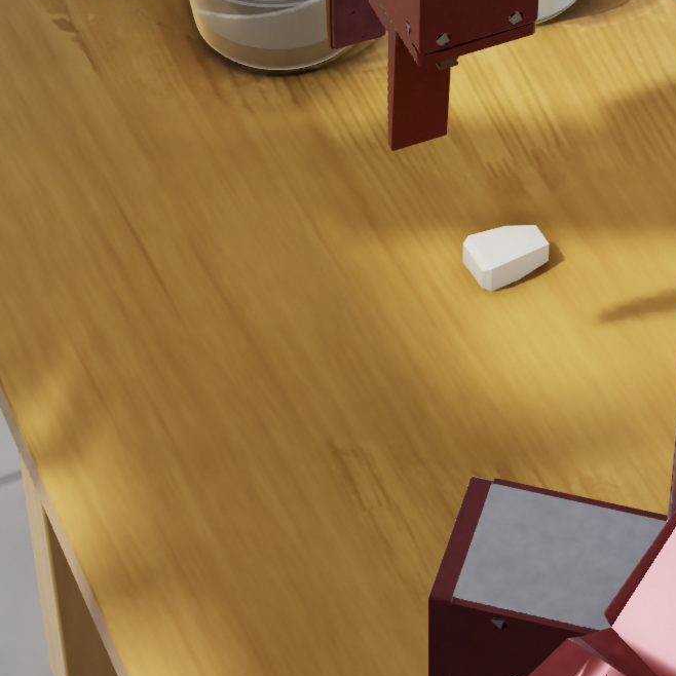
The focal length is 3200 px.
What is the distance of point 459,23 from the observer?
1.069m

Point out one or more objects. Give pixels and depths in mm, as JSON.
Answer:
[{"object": "small white block", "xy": [519, 251], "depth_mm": 1295}]

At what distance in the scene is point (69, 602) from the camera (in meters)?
1.687

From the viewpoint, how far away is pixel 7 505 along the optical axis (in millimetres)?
1858

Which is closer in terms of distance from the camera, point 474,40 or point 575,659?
point 575,659

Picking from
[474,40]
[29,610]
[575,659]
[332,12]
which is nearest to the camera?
[575,659]

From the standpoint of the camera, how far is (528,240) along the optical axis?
1299mm

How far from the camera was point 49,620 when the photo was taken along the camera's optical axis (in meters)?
1.722

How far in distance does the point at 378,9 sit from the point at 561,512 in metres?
0.312

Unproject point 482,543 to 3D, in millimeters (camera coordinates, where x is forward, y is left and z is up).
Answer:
(841, -38, -54)

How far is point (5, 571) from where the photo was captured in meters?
1.826

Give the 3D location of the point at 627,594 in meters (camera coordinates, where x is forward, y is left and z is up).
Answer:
(0.689, -0.062, -0.055)

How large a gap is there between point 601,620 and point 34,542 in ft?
2.927

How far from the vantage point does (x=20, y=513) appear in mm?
1854

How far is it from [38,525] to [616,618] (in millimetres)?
989

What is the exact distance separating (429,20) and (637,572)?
40.6 cm

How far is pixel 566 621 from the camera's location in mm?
824

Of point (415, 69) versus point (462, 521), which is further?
point (415, 69)
